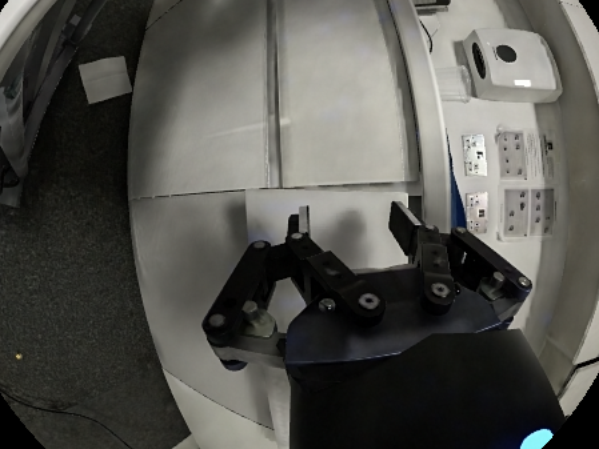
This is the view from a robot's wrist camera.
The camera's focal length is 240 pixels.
Centering the tool tip on the surface at (375, 200) calls for a sideways translation of 1.2 inches right.
To be level with the surface at (364, 140), the gripper must still advance 6.4 inches.
The gripper's vertical error to the surface at (364, 140), expressed in its own frame, is 1.1 inches up.
The gripper's remaining advance to be level with the surface at (375, 200) is 1.3 inches.
To line up with the surface at (226, 148), the gripper must shift left.
